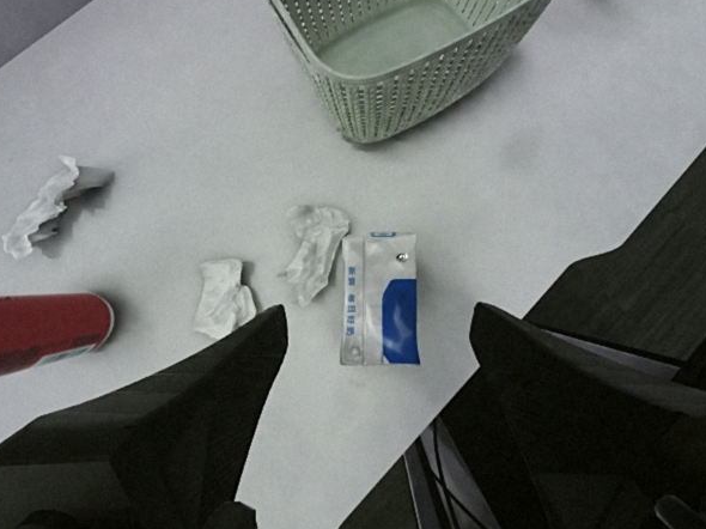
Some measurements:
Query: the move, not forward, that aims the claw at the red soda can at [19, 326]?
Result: left 0.24 m, then down 0.03 m
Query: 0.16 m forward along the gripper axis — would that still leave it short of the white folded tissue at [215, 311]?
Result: no
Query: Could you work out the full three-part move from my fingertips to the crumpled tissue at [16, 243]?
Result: left 0.32 m, then up 0.01 m, then forward 0.10 m
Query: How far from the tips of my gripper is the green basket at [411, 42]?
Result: 0.30 m
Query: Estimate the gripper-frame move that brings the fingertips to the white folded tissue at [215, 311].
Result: left 0.14 m, then down 0.05 m, then forward 0.08 m
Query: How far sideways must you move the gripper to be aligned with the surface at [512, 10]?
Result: right 0.09 m
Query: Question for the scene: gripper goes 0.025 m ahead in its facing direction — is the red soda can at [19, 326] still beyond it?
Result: yes
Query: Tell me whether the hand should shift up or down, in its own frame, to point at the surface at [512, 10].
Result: up
